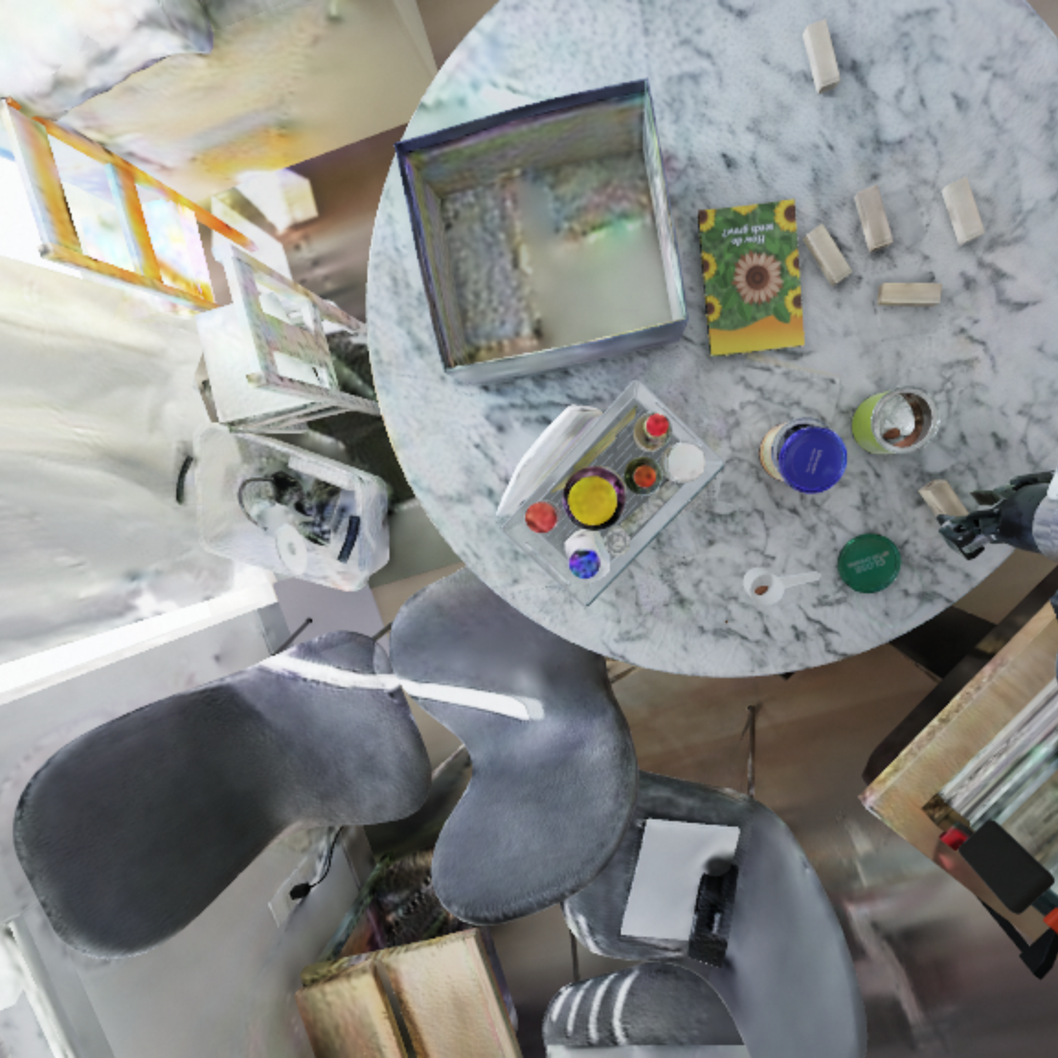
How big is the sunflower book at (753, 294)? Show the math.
Physical size ≈ 19.0 cm
Edges: (745, 205), (759, 350)
Size in pixels = √((759 - 745)² + (350 - 205)²) = 146 px
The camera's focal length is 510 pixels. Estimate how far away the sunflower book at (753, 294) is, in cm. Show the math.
Distance = focal length × physical size / size in pixels = 510 × 19.0 / 146 = 66.4 cm
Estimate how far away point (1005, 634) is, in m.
0.826
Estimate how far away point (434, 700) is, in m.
1.098
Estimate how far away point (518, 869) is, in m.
0.833
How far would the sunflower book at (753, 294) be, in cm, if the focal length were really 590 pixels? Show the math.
Distance = focal length × physical size / size in pixels = 590 × 19.0 / 146 = 76.8 cm
